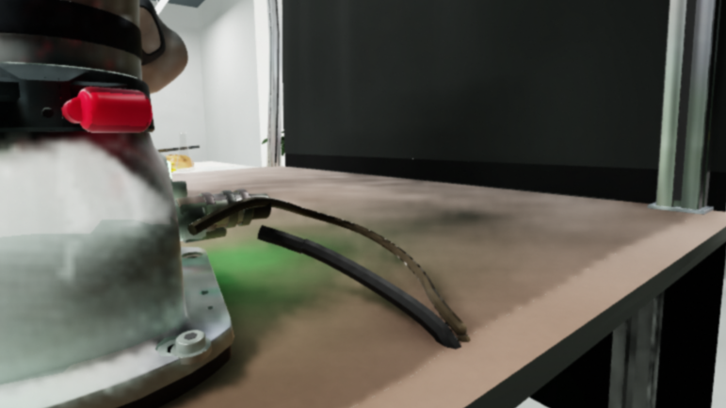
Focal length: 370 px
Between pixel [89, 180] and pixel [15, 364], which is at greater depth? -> pixel [89, 180]
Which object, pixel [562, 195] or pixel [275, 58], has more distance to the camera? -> pixel [275, 58]
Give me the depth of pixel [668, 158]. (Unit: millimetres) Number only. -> 520
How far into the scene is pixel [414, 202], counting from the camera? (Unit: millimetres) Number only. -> 608
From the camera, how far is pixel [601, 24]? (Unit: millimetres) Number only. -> 592
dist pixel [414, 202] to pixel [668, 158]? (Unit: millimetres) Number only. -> 319
